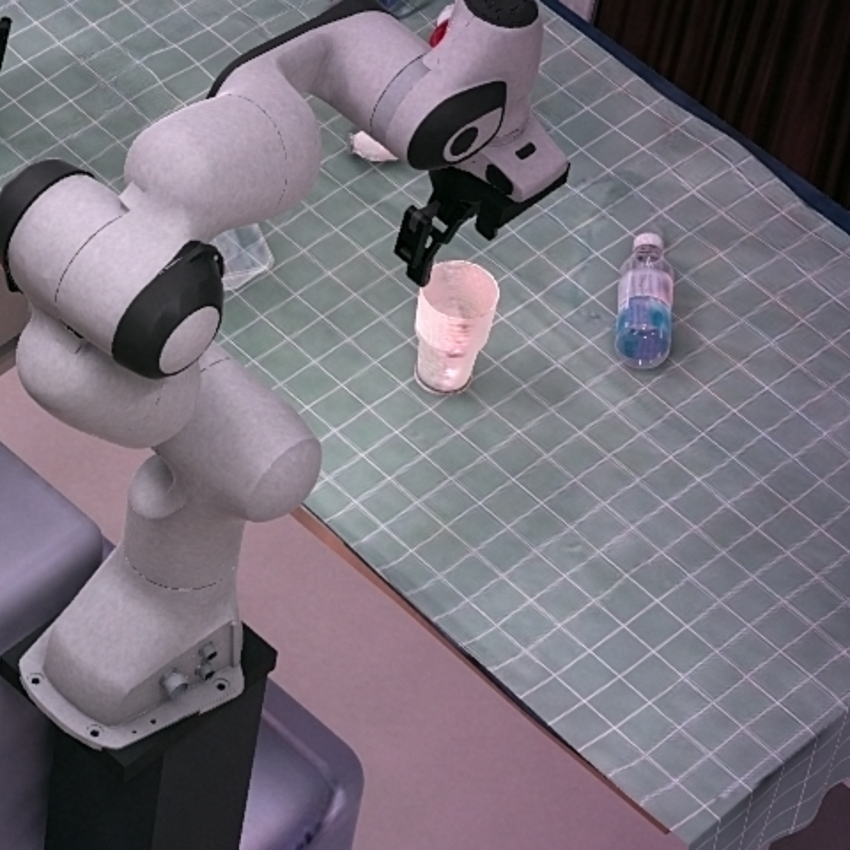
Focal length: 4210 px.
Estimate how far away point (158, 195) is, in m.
3.415
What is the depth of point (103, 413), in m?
3.508
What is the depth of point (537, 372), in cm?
427.7
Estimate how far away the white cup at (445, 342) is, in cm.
442.7
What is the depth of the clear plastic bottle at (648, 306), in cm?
429.1
